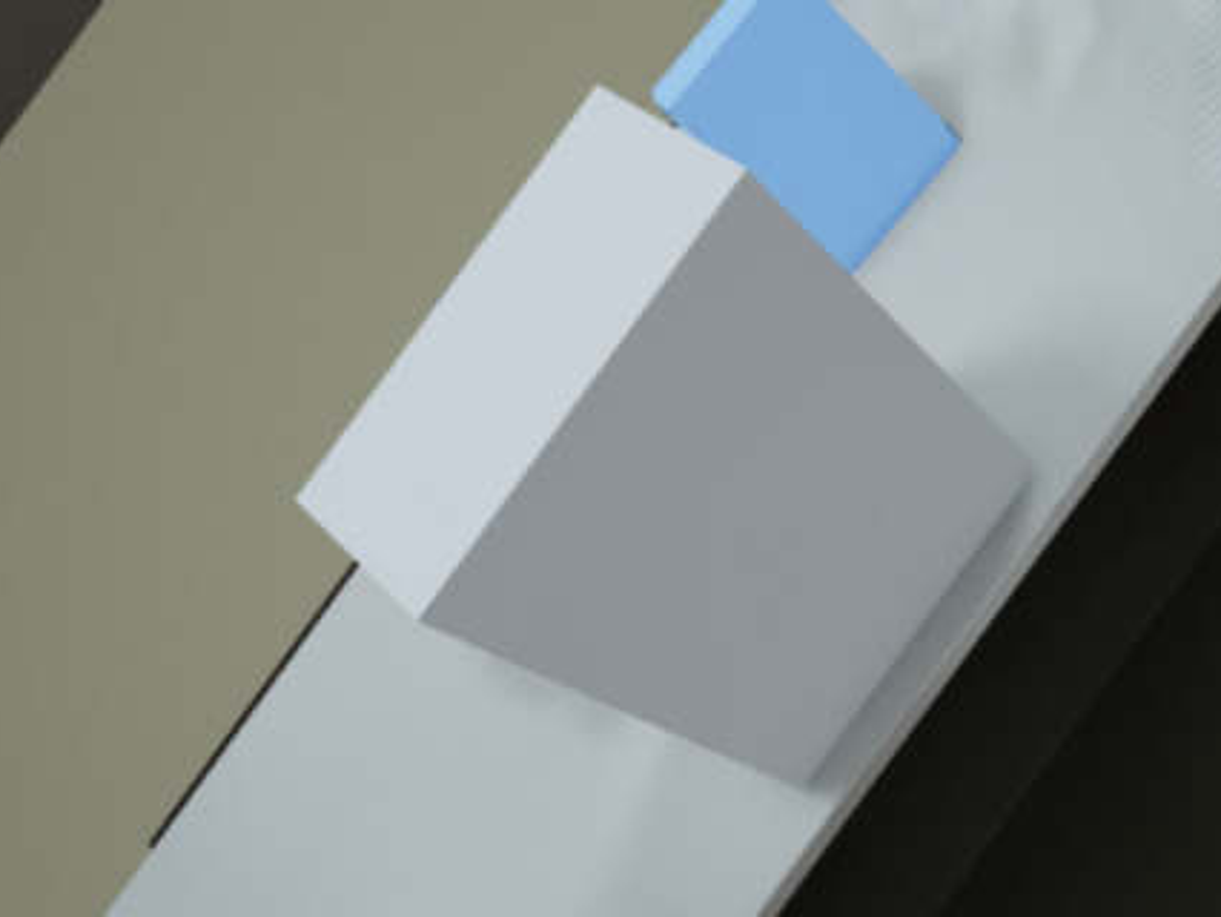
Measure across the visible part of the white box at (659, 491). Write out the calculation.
Physical size ≈ 20.0 cm
Edges: (529, 670), (831, 256)
Size in pixels = sqrt((831 - 529)^2 + (670 - 256)^2) = 512 px
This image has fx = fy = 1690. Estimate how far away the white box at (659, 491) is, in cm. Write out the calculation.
Distance = focal length * physical size / size in pixels = 1690 * 20.0 / 512 = 66.0 cm
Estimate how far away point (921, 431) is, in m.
0.76
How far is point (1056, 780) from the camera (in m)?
1.23
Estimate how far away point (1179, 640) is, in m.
1.25
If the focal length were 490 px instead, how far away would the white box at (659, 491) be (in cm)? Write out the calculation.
Distance = focal length * physical size / size in pixels = 490 * 20.0 / 512 = 19.1 cm
